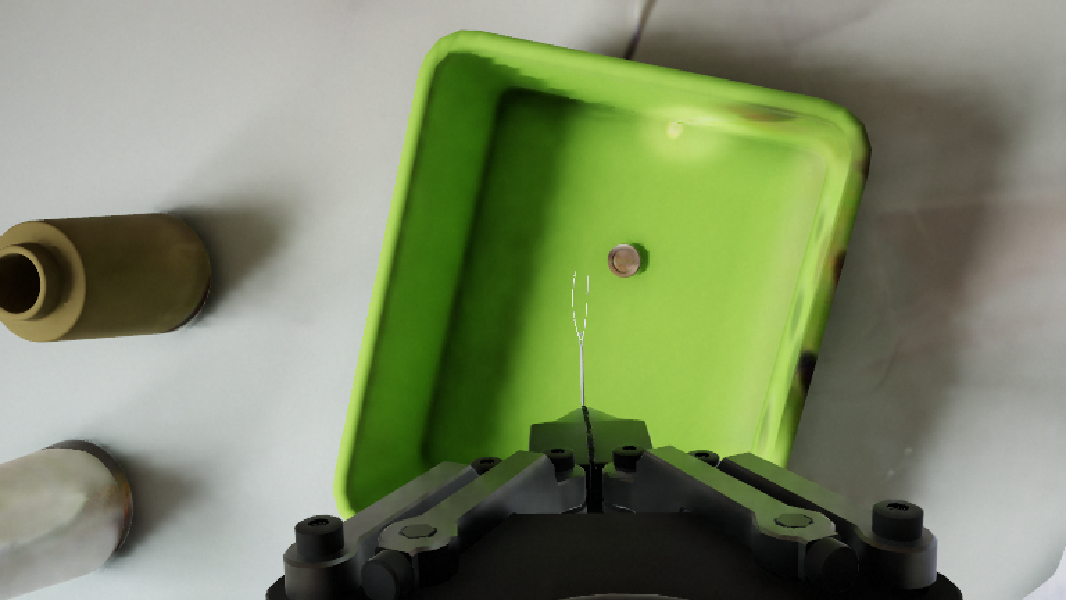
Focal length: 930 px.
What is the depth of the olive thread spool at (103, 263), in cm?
30.7
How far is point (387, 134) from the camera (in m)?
0.321
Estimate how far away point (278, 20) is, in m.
0.329
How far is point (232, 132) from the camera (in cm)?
33.6
